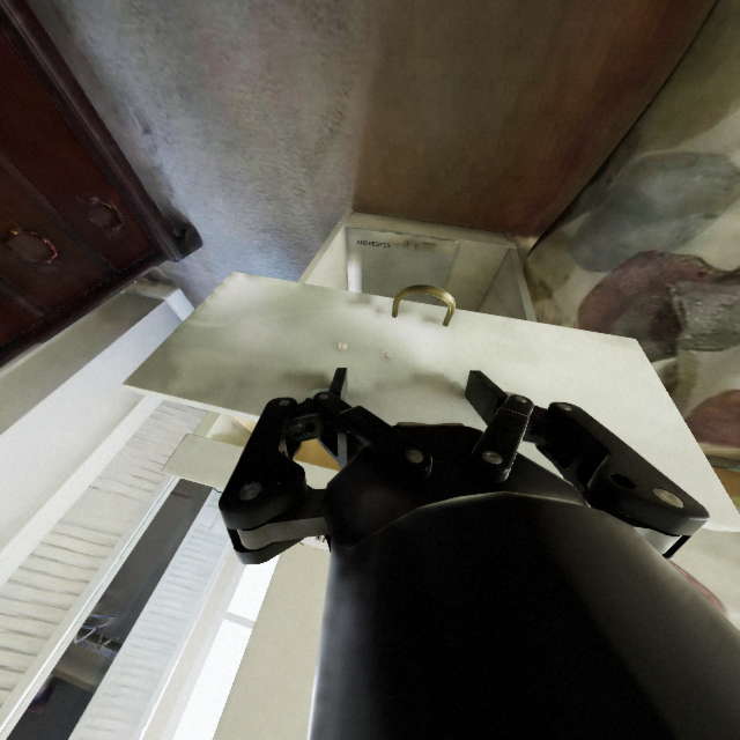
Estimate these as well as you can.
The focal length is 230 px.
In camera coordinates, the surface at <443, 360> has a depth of 0.18 metres.
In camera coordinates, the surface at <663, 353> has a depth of 0.28 metres.
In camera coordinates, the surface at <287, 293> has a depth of 0.22 metres.
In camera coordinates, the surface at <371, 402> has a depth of 0.16 metres.
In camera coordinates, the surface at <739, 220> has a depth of 0.22 metres.
